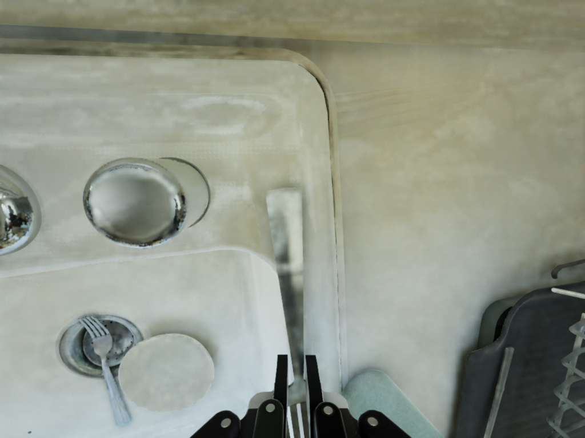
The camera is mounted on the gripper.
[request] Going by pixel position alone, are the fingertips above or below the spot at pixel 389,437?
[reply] above
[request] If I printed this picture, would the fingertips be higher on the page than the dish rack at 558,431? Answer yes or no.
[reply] yes
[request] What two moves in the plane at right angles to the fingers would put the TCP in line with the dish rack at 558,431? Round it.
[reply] 22 cm right / 8 cm down
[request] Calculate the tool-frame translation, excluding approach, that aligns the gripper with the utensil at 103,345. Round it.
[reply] 31 cm left / 11 cm down
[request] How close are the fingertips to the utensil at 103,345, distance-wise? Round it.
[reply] roughly 39 cm
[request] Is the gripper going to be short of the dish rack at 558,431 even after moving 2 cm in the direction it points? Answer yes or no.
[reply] yes
